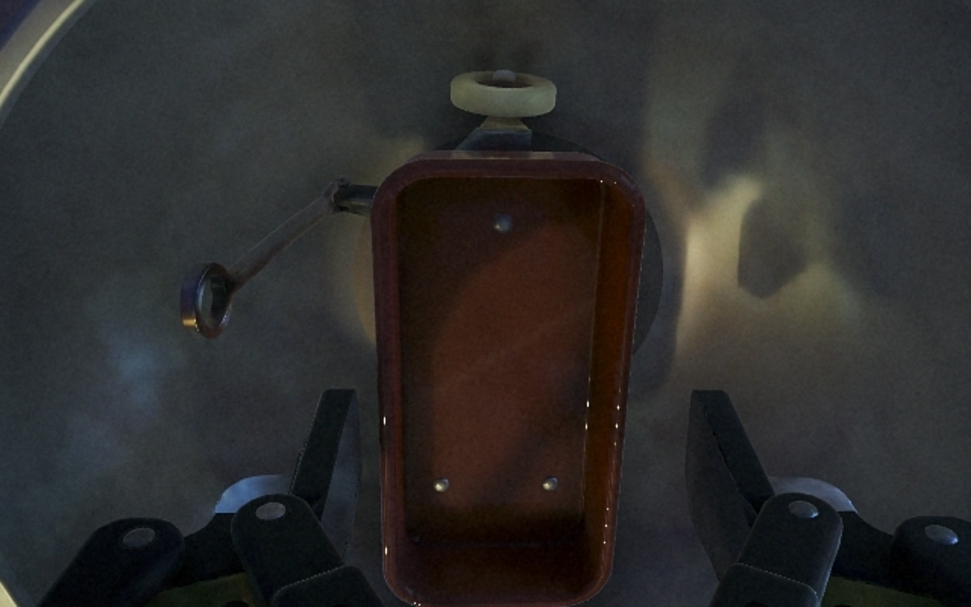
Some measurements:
(1) Advance the TCP 7.7 cm along its approach direction: would it remain short of the spot at pixel (650, 137)? (Y/N)
Solution: N
(2) Based on the wrist camera, what up or down move of the end effector aligns it with the spot at pixel (650, 137)? (in centimeters) Leave out the unit. Use signs: + is up.
Solution: +5.2
(3) left/right distance from the fingertips to the spot at pixel (650, 137)
(in centimeters) Leave out the unit. Use signs: + is right.
Solution: +2.8
(4) is the spot at pixel (810, 202) left of the jaws
(Y/N)
Solution: N
